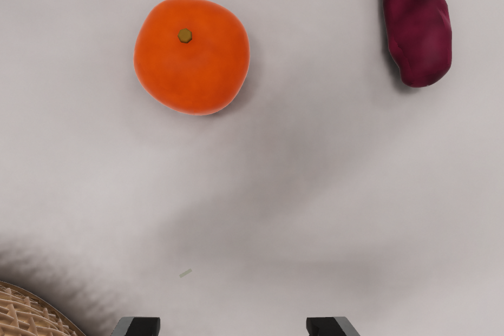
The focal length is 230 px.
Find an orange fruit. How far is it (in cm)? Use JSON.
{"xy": [181, 32], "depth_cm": 12.5}
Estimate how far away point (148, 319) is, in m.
0.086
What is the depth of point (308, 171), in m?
0.177
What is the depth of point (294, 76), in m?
0.181
